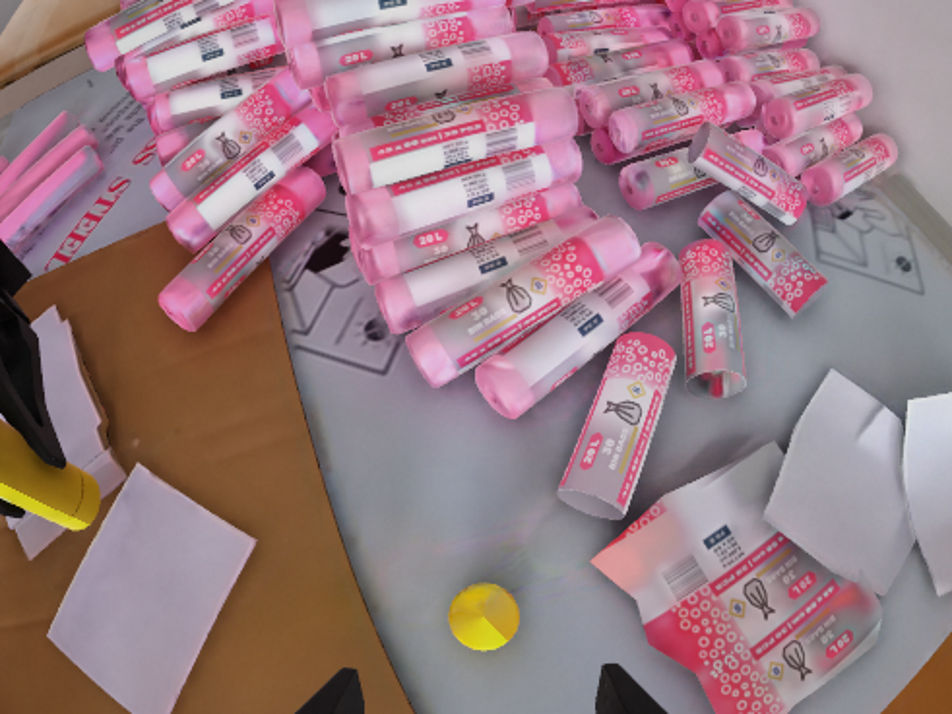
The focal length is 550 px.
Along the gripper's pointing direction, the printed sheet @ column 790, row 610 lies ahead of the fingertips by 8.1 centimeters.
To bring the tool in line with the labelled roll @ column 571, row 332, nudge it right.
Relative to the gripper's fingertips, the surface at column 332, row 37 is positioned 7.6 centimeters to the left, 18.0 centimeters up and 19.0 centimeters forward.
The gripper's remaining advance to be level with the labelled roll @ column 571, row 332 is 16.5 centimeters.
